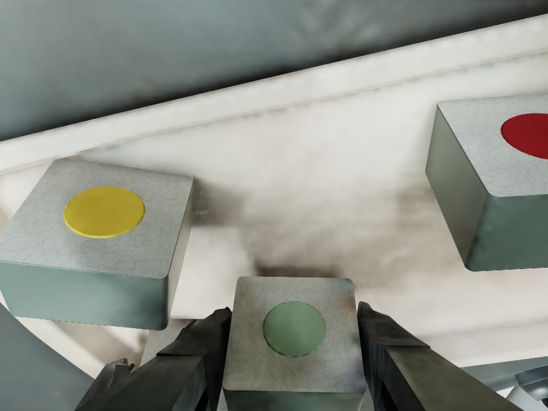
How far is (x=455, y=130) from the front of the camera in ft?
0.292

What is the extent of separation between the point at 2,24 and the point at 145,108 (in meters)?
0.037

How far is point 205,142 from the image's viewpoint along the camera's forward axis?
0.110 metres

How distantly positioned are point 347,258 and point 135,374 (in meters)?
0.077

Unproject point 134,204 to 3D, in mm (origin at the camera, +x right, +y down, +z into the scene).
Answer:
(-35, 0, 104)

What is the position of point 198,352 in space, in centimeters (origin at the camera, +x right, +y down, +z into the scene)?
(-1.9, 3.6, 10.1)

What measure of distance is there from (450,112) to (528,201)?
0.102ft

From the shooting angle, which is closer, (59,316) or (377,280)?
(59,316)

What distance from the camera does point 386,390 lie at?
0.106m

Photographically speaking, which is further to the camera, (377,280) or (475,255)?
(377,280)

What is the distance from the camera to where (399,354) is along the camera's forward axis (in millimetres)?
96

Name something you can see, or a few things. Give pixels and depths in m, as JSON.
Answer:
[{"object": "rectangular block", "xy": [71, 228], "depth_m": 0.095}]

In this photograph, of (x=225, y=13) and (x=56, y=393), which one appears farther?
(x=56, y=393)

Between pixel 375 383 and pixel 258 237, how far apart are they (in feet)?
0.182

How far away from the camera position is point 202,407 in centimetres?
10.6

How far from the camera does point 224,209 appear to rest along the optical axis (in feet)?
0.413

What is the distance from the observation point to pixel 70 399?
0.224 meters

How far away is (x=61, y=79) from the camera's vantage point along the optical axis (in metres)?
0.102
